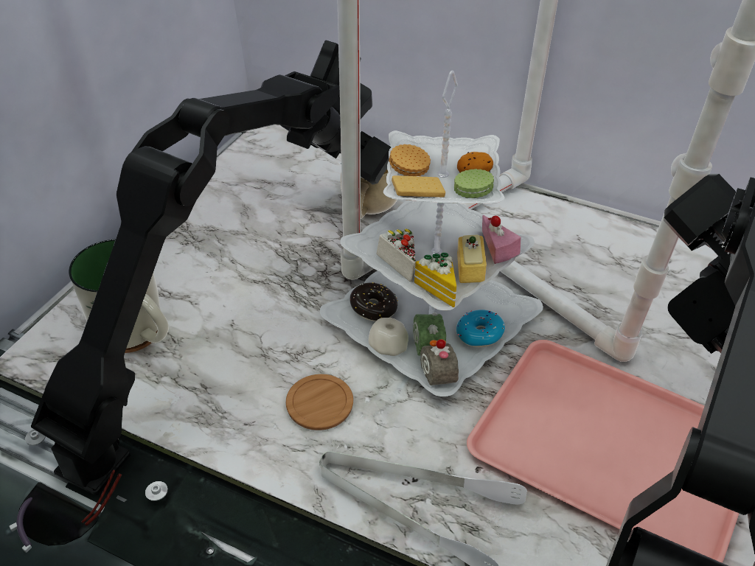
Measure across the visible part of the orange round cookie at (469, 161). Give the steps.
Physical size ≈ 4.3 cm
Opposite edges: (457, 162), (493, 160)
Size in the image = √((493 - 457)² + (162 - 160)²) = 36 px
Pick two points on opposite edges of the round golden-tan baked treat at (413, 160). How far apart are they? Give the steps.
Physical size ≈ 5.0 cm
Opposite edges: (389, 157), (429, 163)
Size in the image = √((429 - 389)² + (163 - 157)²) = 40 px
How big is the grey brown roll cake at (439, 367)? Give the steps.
Physical size ≈ 5.8 cm
Opposite edges: (435, 340), (442, 384)
Size in the image = √((442 - 435)² + (384 - 340)²) = 45 px
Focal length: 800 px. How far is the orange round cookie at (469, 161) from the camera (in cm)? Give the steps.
Distance from the camera = focal length · physical size / size in the image = 800 · 4.3 / 36 = 95.6 cm
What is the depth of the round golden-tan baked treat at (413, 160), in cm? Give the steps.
Distance from the camera = focal length · physical size / size in the image = 800 · 5.0 / 40 = 100.0 cm
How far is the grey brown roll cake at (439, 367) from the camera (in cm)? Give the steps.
Distance from the camera = focal length · physical size / size in the image = 800 · 5.8 / 45 = 103.1 cm
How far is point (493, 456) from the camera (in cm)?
97.9
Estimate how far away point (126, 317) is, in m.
0.881
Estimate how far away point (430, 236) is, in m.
1.078
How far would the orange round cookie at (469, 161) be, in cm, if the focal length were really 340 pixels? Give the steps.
Distance from the camera = focal length · physical size / size in the image = 340 · 4.3 / 36 = 40.6 cm
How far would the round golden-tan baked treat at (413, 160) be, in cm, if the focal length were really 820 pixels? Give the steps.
Distance from the camera = focal length · physical size / size in the image = 820 · 5.0 / 40 = 102.5 cm
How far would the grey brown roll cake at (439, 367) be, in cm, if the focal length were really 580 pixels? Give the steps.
Distance from the camera = focal length · physical size / size in the image = 580 · 5.8 / 45 = 74.8 cm
